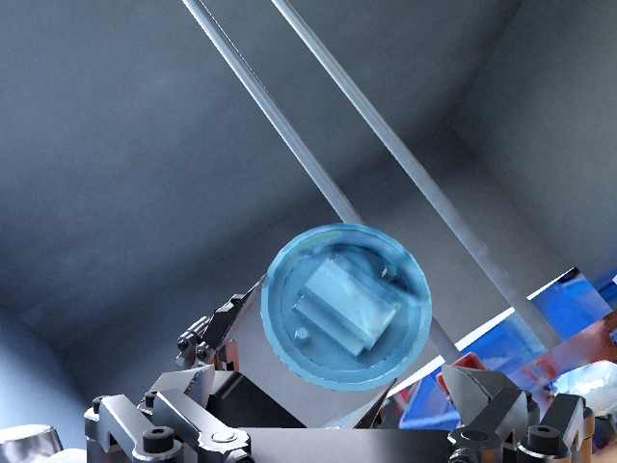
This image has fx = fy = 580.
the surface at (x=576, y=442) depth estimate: 14.1 cm.
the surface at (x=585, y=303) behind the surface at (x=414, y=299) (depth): 94.9 cm.
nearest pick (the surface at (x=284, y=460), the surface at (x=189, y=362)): The surface at (x=284, y=460).
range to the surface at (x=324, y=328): 29.9 cm.
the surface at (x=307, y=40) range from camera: 109.2 cm.
